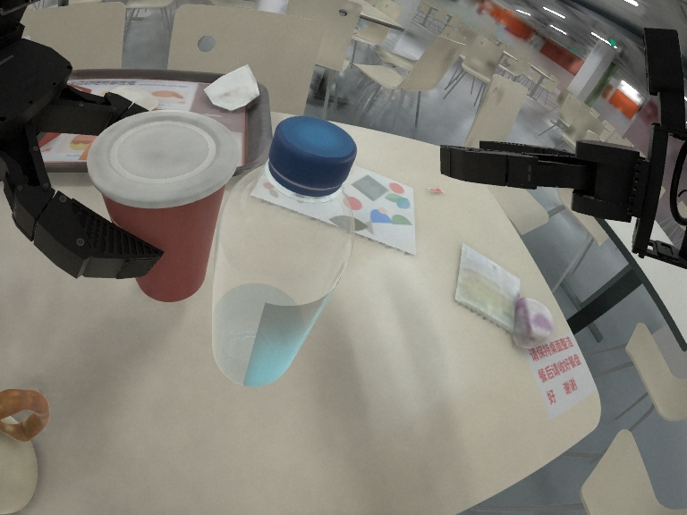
sensor-to-clear water bottle at <270, 267> distance:
12.8 centimetres
the surface at <577, 153> depth value:
20.0 centimetres
the white napkin at <225, 89> depth value:
47.3 centimetres
closer to camera (the flat square package at <475, 286> vs the surface at <626, 195>):
the surface at <626, 195>
nearest to cam (the white paper at <561, 389>|the surface at <496, 152>):
the surface at <496, 152>
